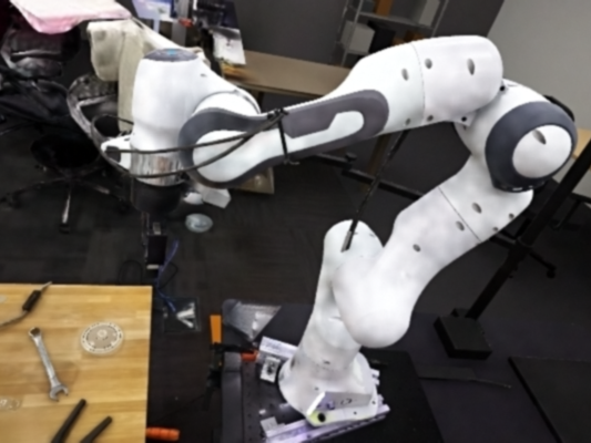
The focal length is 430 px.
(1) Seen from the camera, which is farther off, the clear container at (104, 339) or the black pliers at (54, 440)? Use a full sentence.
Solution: Looking at the clear container at (104, 339) and the black pliers at (54, 440), the one further back is the clear container.
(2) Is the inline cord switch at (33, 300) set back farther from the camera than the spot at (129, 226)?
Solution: Nope
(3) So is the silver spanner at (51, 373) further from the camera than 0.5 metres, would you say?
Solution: Yep
